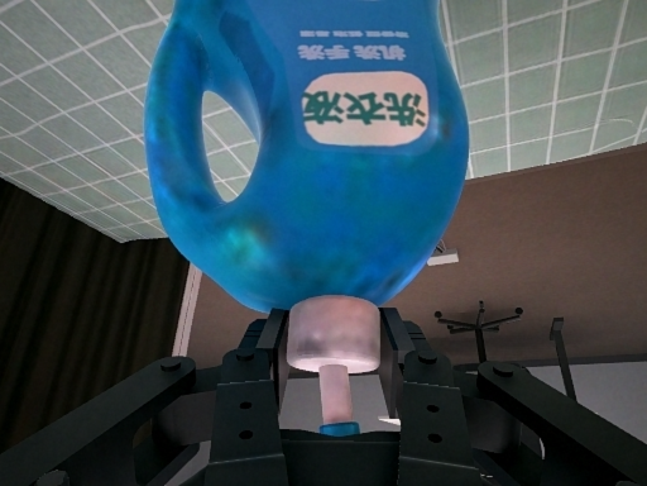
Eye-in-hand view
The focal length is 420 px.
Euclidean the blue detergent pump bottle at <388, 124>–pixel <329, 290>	59 millimetres.
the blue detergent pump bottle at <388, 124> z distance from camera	144 millimetres.
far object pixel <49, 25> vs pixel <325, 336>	Pixel <49, 25>.
